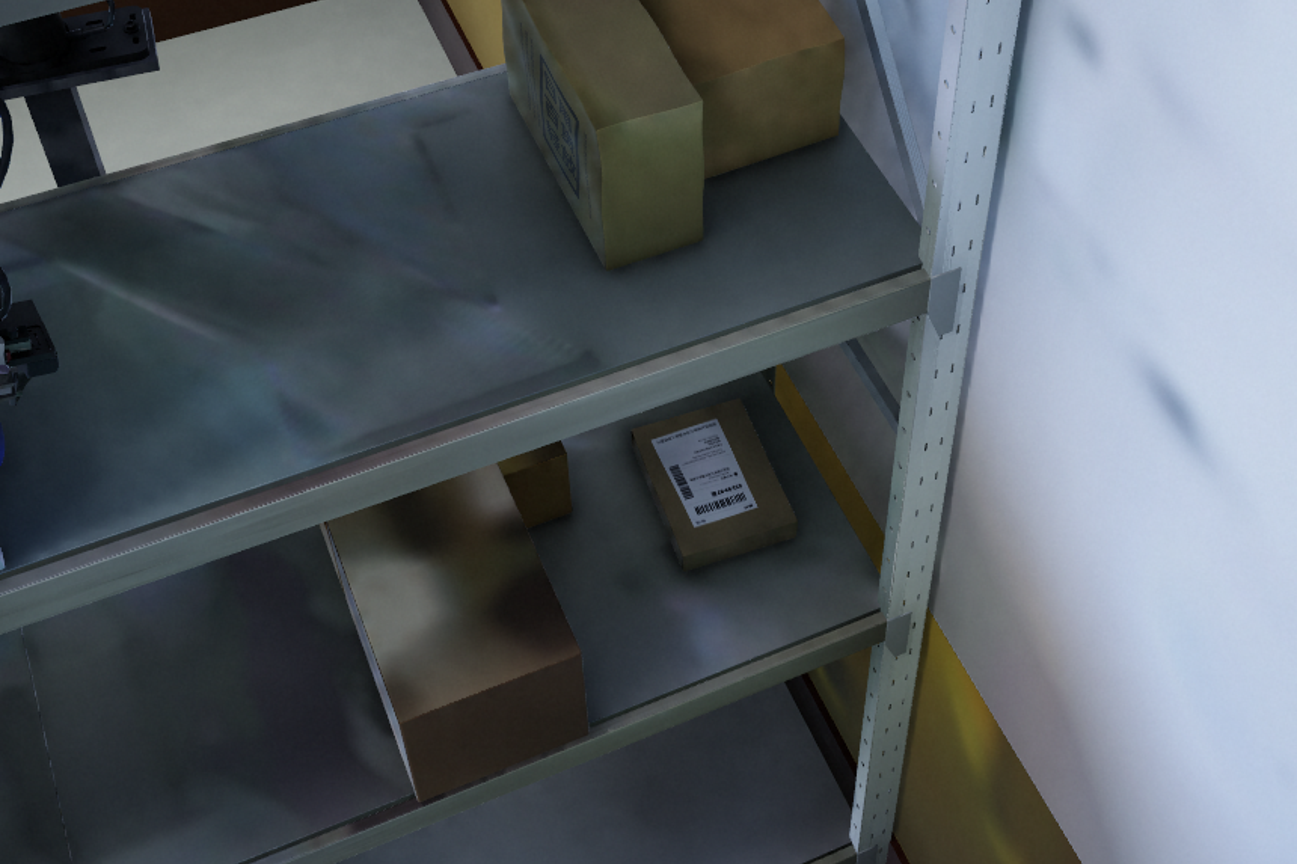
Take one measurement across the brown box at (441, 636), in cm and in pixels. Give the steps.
True span ≈ 18.8 cm
Opposite edges: (368, 663), (556, 596)
Span in the image = √((556 - 368)² + (663 - 596)²) = 200 px
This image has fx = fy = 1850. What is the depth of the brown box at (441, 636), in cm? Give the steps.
Depth = focal length · true span / span in the image = 1850 · 18.8 / 200 = 173.9 cm
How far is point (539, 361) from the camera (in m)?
1.500
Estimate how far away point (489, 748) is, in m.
1.802
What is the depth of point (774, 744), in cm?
248.1
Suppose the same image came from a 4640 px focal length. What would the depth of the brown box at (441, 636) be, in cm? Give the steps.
Depth = focal length · true span / span in the image = 4640 · 18.8 / 200 = 436.2 cm
